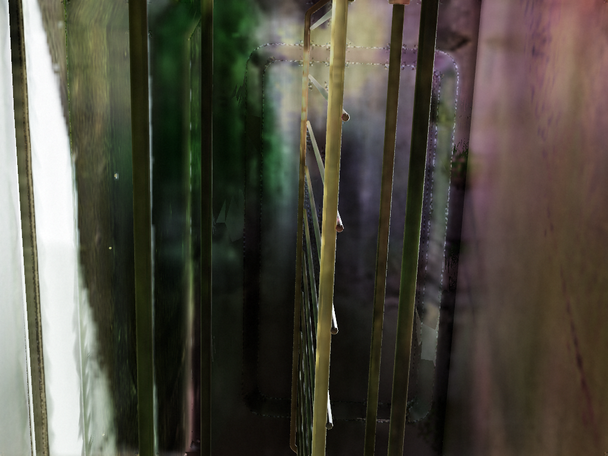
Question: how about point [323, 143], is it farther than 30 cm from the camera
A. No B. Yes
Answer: B

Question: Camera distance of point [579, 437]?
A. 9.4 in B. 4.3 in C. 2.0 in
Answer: A

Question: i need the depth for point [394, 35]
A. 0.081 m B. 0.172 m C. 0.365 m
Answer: C

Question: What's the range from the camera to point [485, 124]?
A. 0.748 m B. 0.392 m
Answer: B

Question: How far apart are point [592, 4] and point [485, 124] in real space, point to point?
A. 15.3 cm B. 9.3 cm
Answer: A

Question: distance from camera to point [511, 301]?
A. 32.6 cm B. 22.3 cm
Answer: A

